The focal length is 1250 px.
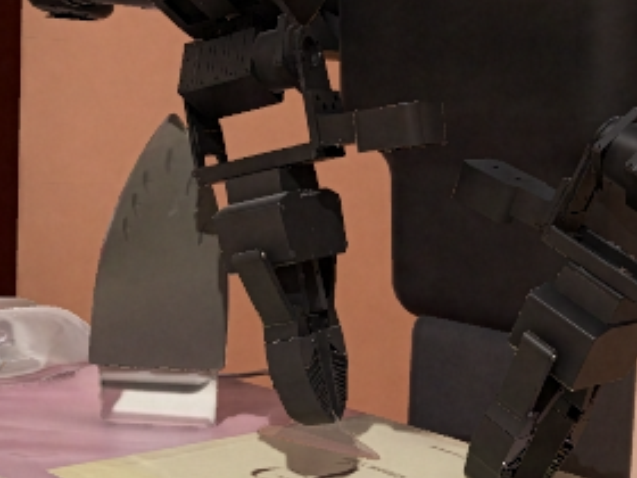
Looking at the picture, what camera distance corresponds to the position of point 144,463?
897 millimetres

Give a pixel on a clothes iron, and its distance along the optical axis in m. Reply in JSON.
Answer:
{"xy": [178, 272], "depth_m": 1.016}

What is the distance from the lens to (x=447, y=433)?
112.2 cm

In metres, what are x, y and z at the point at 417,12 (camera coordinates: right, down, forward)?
(0.085, -0.194, 1.066)

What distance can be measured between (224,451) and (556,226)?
0.31m

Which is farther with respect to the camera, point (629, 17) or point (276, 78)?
point (629, 17)

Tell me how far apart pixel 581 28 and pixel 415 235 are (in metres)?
0.27

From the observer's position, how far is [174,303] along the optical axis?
101.2 cm

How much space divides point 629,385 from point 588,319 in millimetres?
357

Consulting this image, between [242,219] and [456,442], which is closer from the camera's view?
[242,219]

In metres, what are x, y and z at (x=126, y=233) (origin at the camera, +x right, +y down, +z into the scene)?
(-0.159, -0.005, 1.024)

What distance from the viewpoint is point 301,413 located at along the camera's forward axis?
0.83 m

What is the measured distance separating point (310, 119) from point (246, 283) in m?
0.11

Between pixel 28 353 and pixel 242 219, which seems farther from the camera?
pixel 28 353

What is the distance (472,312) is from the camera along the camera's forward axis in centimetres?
109.2

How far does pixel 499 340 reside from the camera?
42.39 inches

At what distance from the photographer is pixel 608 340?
0.78 metres

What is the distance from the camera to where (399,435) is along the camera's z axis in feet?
3.29
